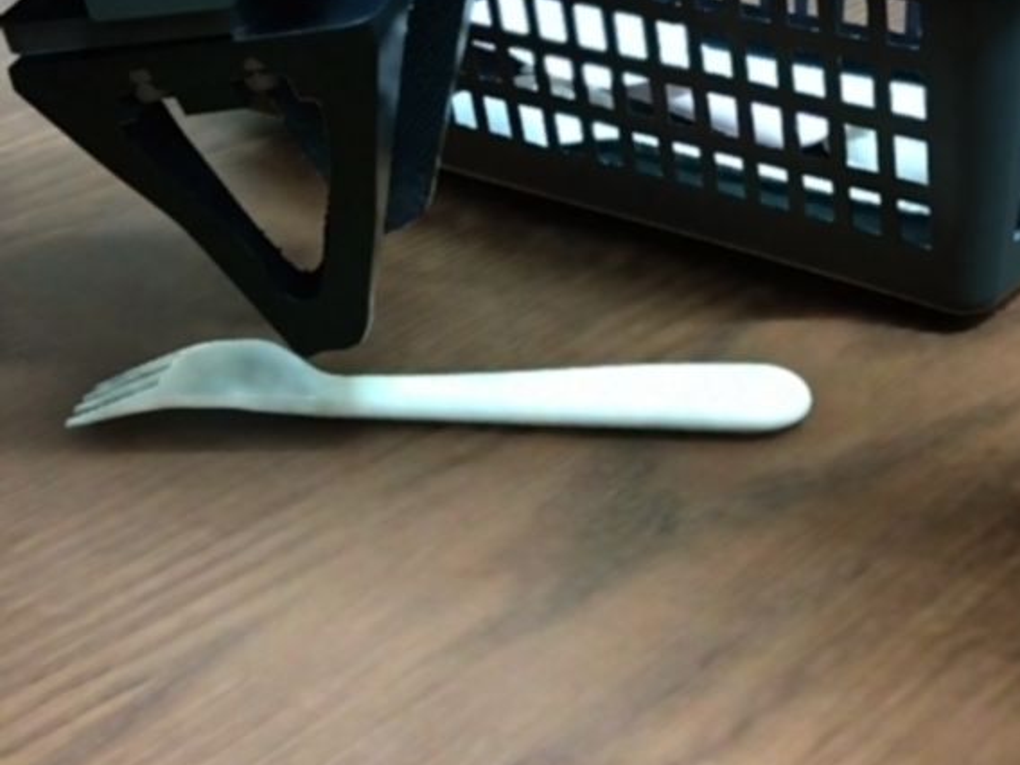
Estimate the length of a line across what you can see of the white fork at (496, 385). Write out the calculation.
Real size: about 15.4 cm
Edge pixels: (102, 382), (807, 388)
Apparent size = sqrt((807 - 102)^2 + (388 - 382)^2) = 705 px
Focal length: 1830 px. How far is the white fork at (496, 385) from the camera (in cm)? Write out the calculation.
Depth = focal length * real size / apparent size = 1830 * 15.4 / 705 = 40.0 cm
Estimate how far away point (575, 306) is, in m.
0.426
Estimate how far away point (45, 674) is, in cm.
32.8
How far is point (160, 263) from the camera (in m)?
0.469
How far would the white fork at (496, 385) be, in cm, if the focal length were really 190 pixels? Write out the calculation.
Depth = focal length * real size / apparent size = 190 * 15.4 / 705 = 4.2 cm
